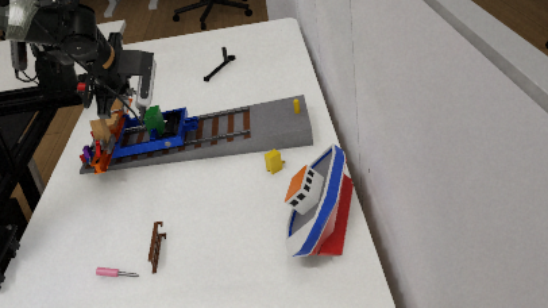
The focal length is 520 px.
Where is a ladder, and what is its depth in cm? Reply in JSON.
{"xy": [155, 255], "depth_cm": 82.1}
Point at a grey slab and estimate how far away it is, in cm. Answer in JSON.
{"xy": [258, 131], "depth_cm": 103.9}
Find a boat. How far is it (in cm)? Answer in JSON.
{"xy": [313, 224], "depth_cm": 73.0}
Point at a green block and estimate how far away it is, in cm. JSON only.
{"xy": [155, 120], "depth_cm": 106.5}
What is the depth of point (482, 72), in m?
0.368
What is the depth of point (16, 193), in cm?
240.1
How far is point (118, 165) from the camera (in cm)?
106.7
